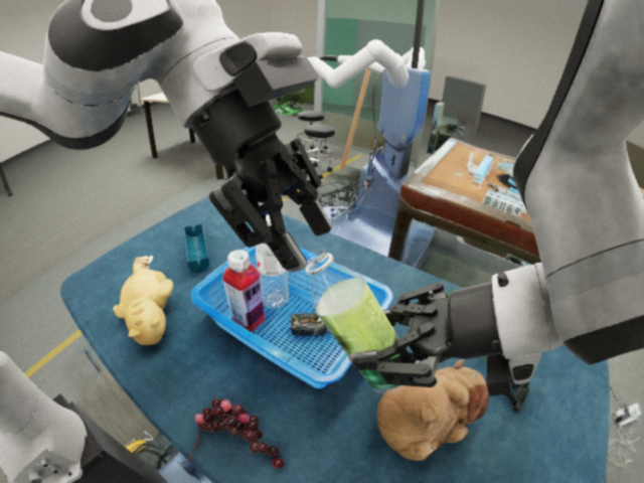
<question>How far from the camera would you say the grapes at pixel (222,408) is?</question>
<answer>0.454 metres</answer>
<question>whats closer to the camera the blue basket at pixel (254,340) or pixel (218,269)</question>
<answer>the blue basket at pixel (254,340)</answer>
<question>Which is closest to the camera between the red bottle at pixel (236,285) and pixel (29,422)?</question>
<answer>pixel (29,422)</answer>
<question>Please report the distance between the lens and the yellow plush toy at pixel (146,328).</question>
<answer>0.557 metres</answer>
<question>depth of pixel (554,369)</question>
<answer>0.572 metres</answer>
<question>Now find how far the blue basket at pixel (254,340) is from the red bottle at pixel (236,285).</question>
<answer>0.108 metres</answer>
